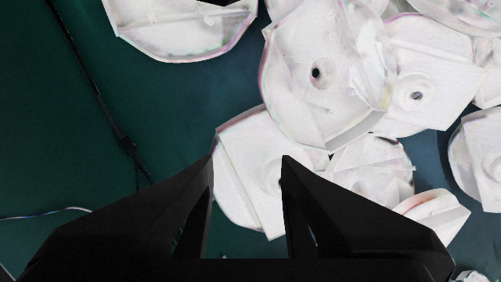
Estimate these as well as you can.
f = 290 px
### Is the black cord seen at x=123, y=142 at a distance of less than 330mm from the tips of the gripper fingers? Write 1 for yes and 0 for no.
1

### Figure out whether pixel x=157, y=109 lies left or right of the hand. Tell me briefly.
Should be left.

### To grab pixel x=290, y=99, do I steer left or right? Tell me briefly.
I'd say right.

### Would the hand remain short of pixel x=157, y=109 following a 200mm forward move along its axis? Write 1 for yes and 0 for no.
0

### Quick one: lateral offset from the jaws to pixel x=255, y=113? Measure in millimetres. Tell me briefly.
My estimate is 5mm to the right.

